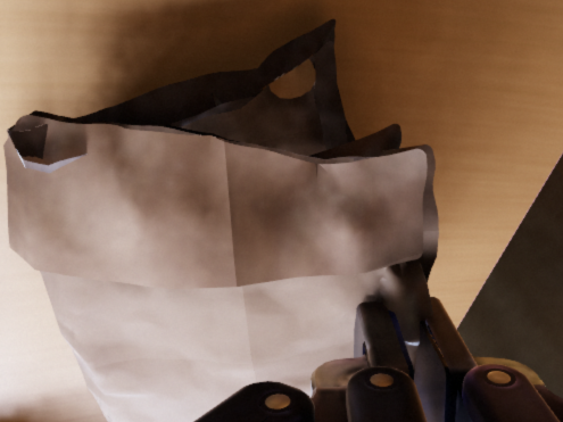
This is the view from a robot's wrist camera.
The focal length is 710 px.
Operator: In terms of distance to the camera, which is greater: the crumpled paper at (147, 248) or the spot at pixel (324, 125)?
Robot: the spot at pixel (324, 125)
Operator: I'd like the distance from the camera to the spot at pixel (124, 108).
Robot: About 14.4 cm.
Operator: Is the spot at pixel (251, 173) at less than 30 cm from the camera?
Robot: yes
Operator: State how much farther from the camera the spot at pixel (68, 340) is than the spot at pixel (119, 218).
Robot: by 3.2 cm
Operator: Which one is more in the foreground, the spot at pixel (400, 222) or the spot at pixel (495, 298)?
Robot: That's the spot at pixel (400, 222).
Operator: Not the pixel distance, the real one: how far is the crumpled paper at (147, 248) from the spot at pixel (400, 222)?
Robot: Somewhere around 5.1 cm.
